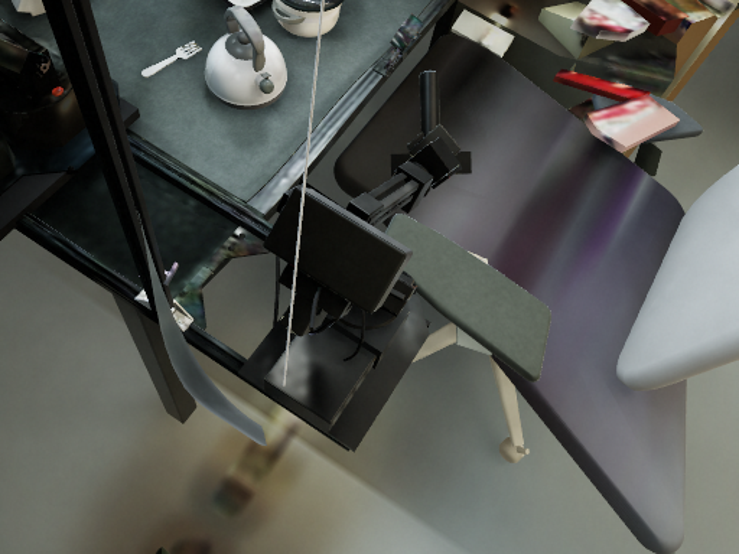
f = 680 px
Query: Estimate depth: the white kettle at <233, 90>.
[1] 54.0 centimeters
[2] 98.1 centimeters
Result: 2
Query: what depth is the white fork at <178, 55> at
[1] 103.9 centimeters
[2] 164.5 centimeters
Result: 1
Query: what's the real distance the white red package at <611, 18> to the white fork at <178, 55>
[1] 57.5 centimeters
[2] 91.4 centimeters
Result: 2
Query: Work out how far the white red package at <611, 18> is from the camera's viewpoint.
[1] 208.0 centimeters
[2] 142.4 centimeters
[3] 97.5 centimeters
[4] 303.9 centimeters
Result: 2
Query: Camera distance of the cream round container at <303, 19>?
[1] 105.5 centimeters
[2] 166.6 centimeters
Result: 1
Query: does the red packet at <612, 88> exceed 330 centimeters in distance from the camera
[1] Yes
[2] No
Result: 2
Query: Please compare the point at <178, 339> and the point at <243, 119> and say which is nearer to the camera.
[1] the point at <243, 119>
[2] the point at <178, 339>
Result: 2
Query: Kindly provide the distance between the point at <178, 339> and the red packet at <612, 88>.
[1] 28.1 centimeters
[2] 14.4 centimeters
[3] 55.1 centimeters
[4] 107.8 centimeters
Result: 4
